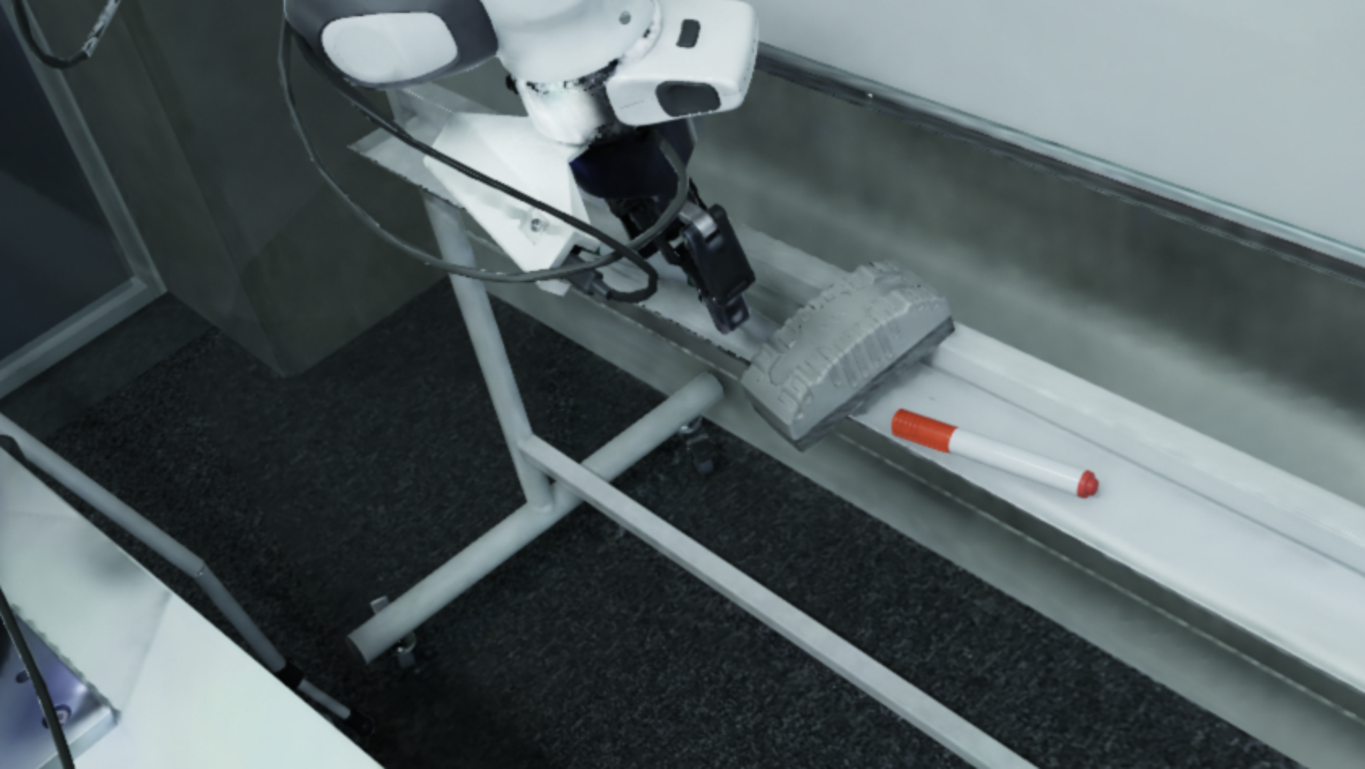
1. Estimate the grey whiteboard eraser near 821,357's real width, not how big it looks in the image. Tell me briefly.
I'd say 75mm.
2. how long is the grey whiteboard eraser near 821,357
Tell me briefly.
Approximately 140mm.
3. Work out how far the white marker near 1023,463 is from the grey whiteboard eraser near 821,357. Tell me briefly.
Approximately 141mm.
